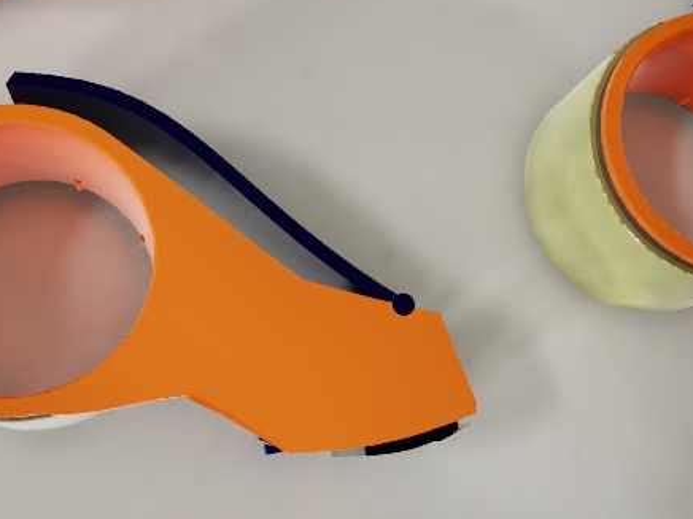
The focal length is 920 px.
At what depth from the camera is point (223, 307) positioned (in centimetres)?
23.4

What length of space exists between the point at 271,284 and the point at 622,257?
111 mm

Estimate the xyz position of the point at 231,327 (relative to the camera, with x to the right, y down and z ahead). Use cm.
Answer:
(-2.9, 1.8, 23.4)

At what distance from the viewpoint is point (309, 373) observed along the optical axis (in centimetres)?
23.5

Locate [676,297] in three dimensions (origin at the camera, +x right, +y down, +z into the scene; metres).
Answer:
(0.103, 0.012, 0.292)

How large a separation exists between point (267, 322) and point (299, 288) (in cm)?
1.3

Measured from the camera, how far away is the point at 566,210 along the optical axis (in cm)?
29.2

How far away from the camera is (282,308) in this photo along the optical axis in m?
0.237

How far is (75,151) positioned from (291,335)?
79mm

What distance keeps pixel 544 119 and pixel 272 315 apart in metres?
0.138

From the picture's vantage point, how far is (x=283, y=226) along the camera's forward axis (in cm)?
24.3

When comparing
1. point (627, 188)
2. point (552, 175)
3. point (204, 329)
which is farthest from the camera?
point (552, 175)

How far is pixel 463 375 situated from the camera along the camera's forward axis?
0.243 metres

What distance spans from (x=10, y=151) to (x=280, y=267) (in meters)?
0.085

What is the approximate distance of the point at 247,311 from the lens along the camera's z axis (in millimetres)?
235

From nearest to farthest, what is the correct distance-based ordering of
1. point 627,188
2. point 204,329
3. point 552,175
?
point 204,329 → point 627,188 → point 552,175

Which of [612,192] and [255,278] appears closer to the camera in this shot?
[255,278]

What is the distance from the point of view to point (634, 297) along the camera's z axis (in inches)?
11.88

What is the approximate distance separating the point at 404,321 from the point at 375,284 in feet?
0.040

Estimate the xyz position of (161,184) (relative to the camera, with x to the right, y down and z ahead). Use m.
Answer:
(-0.048, -0.020, 0.238)

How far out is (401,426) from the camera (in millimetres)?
237

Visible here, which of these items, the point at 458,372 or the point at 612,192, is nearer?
the point at 458,372

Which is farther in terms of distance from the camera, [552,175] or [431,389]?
[552,175]
